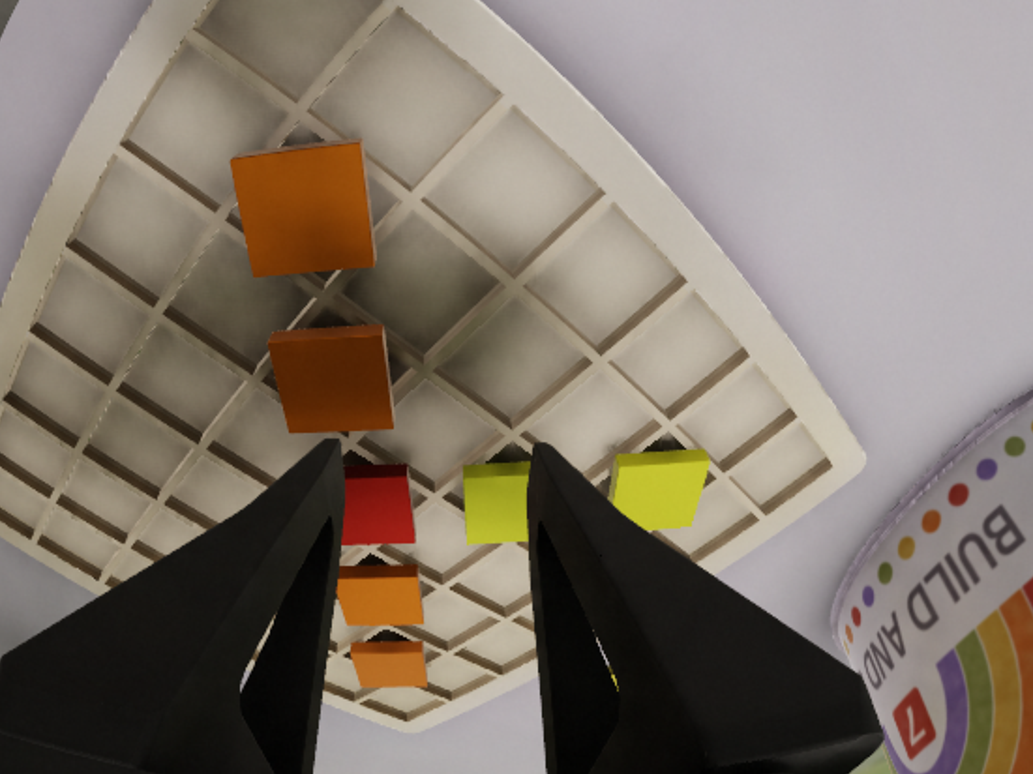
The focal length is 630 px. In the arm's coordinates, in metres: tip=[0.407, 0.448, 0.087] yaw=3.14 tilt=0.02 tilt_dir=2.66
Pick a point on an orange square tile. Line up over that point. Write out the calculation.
Orange square tile: at (317, 400)
Spot straight below the gripper: (436, 358)
Error right in the picture ≈ -0.028 m
Error up in the picture ≈ -0.005 m
Picture right, in the arm's axes = (cos(yaw), sin(yaw)) = (cos(3.14), sin(3.14)) = (-1.000, 0.002)
Picture up, in the arm's axes = (-sin(yaw), cos(yaw)) = (-0.002, -1.000)
Move = error right · picture right + error up · picture up = -0.028 · (-1.000, 0.002) + (-0.005) · (-0.002, -1.000) = (0.028, 0.005) m
Goal = tip + move = (0.407, 0.448) + (0.028, 0.005) = (0.435, 0.453) m
Length of the move = √(0.028² + 0.005²) = 0.028 m
Lined up to begin with (within 0.02 m)? 0.028 ≥ 0.02, so no
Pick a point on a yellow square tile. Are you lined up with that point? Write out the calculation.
Yellow square tile: at (655, 482)
Spot straight below the gripper: (436, 358)
Error right in the picture ≈ 0.058 m
Error up in the picture ≈ -0.031 m
Picture right, in the arm's axes = (cos(yaw), sin(yaw)) = (cos(3.14), sin(3.14)) = (-1.000, 0.002)
Picture up, in the arm's axes = (-sin(yaw), cos(yaw)) = (-0.002, -1.000)
Move = error right · picture right + error up · picture up = 0.058 · (-1.000, 0.002) + (-0.031) · (-0.002, -1.000) = (-0.058, 0.031) m
Goal = tip + move = (0.407, 0.448) + (-0.058, 0.031) = (0.349, 0.479) m
Length of the move = √((-0.058)² + 0.031²) = 0.066 m
Lined up (within 0.02 m)? 0.066 ≥ 0.02, so no
